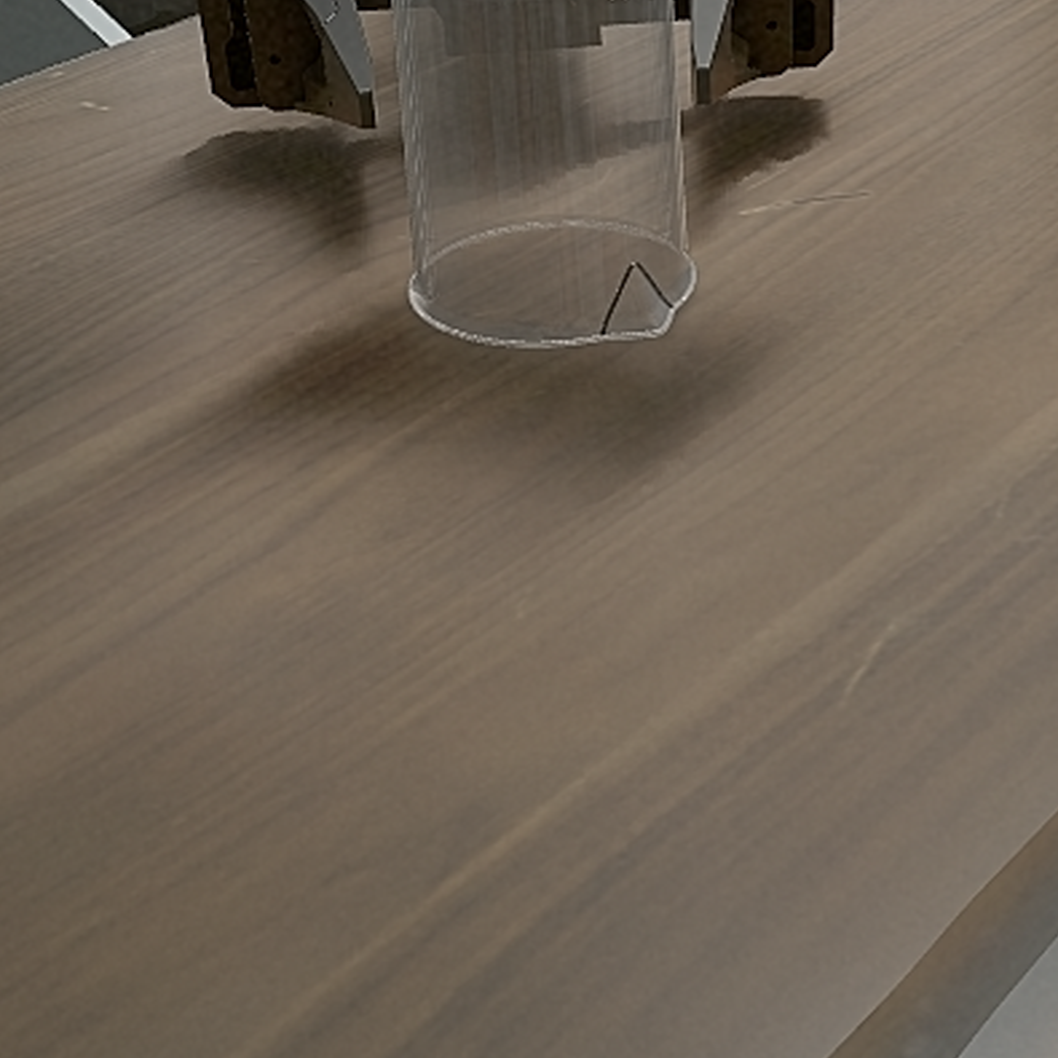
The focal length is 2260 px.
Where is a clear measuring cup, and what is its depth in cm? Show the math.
Position in the image: (595, 172)
Endpoints: (405, 156), (679, 139)
Size in pixels = √((679 - 405)² + (156 - 139)²) = 275 px
Actual size ≈ 6.8 cm
Distance = focal length · actual size / size in pixels = 2260 · 6.8 / 275 = 55.9 cm
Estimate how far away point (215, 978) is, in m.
0.363
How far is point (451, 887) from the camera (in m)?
0.381
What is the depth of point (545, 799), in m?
0.401
